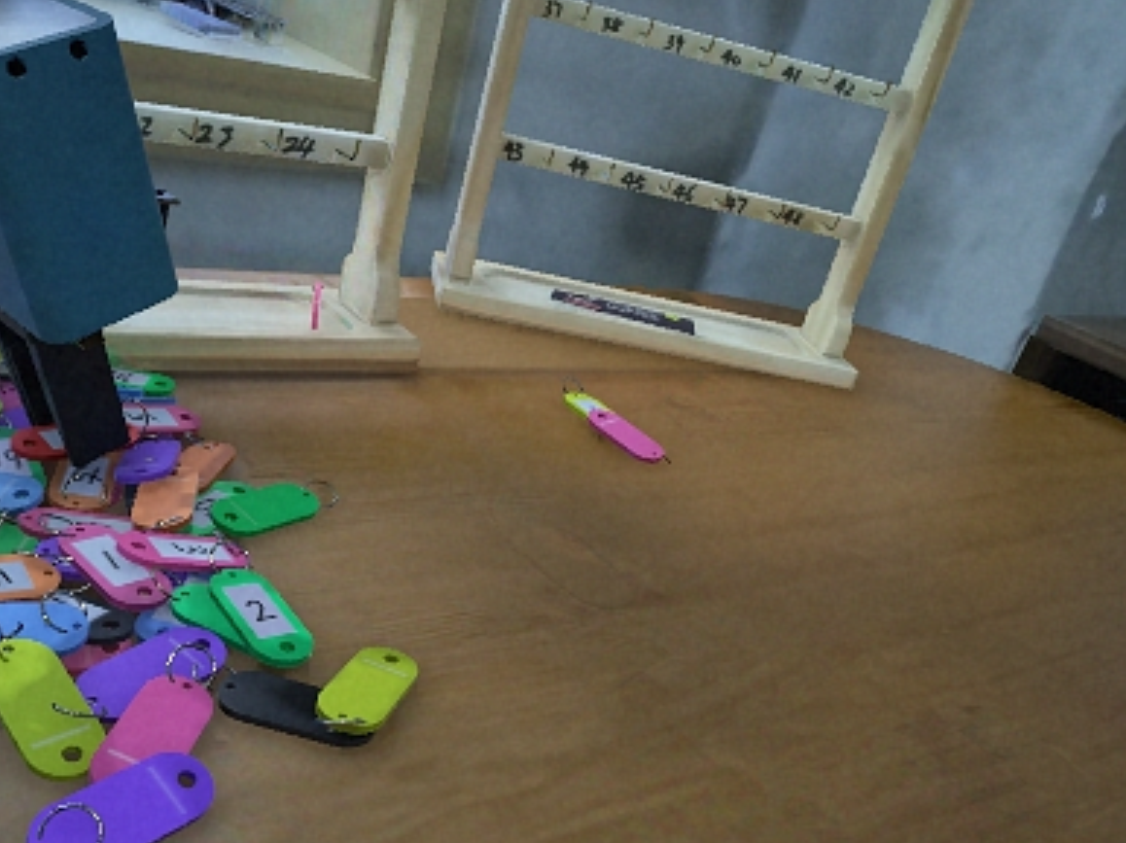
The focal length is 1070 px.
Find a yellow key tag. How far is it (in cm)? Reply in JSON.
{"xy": [377, 669], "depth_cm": 34.7}
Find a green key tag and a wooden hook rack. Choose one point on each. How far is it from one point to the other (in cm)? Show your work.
Green key tag: at (196, 602), depth ≈ 35.2 cm
Wooden hook rack: at (474, 284), depth ≈ 71.9 cm
Difference across the image ≈ 19.2 cm
Depth difference = 71.9 - 35.2 = 36.7 cm
Total distance = √(difference across the image² + depth difference²) = √(19.2² + 36.7²) = 41.4 cm
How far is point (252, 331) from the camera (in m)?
0.539
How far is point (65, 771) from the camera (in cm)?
28.0
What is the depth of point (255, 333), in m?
0.536
